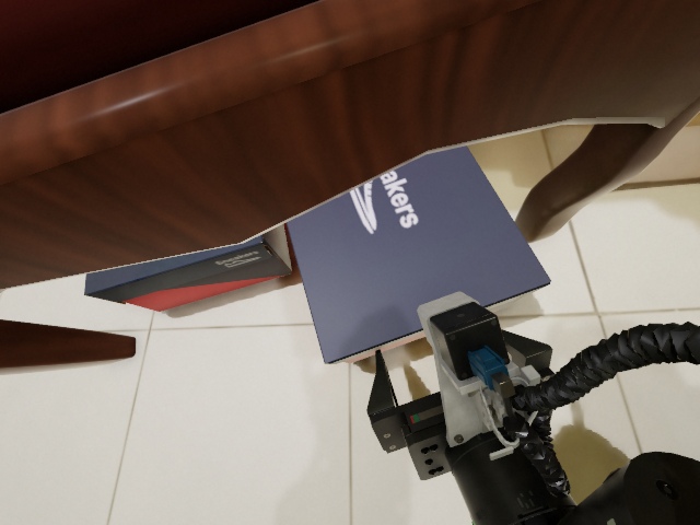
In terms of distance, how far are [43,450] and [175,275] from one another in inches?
12.95

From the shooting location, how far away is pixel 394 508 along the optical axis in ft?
1.00

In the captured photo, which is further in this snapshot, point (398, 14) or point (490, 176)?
point (490, 176)

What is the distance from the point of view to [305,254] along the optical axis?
295 millimetres

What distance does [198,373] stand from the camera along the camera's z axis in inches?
15.27

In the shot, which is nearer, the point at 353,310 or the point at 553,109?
the point at 553,109

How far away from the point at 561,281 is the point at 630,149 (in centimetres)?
19.4

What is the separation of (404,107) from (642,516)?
0.16 metres

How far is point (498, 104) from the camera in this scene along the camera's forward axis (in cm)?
12.7

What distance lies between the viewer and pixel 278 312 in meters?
0.40

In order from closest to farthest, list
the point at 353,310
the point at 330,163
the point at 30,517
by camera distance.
the point at 330,163
the point at 353,310
the point at 30,517

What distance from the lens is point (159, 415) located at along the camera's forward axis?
37.7 cm

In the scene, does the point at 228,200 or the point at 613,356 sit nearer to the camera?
the point at 613,356

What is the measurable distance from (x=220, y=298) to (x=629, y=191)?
590mm

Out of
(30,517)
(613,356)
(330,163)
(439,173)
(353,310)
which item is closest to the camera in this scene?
(613,356)

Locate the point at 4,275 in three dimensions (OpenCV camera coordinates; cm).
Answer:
(-17.9, 0.7, 14.6)

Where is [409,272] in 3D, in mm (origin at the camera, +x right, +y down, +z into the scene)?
(57, 10, 271)

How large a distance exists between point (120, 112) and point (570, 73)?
0.579 feet

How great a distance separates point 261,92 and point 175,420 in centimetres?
43.2

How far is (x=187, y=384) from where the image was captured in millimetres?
385

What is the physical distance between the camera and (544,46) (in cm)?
10.6

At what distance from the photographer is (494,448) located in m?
0.17

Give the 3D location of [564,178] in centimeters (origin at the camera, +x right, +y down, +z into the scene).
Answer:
(20.5, -8.0, 27.0)
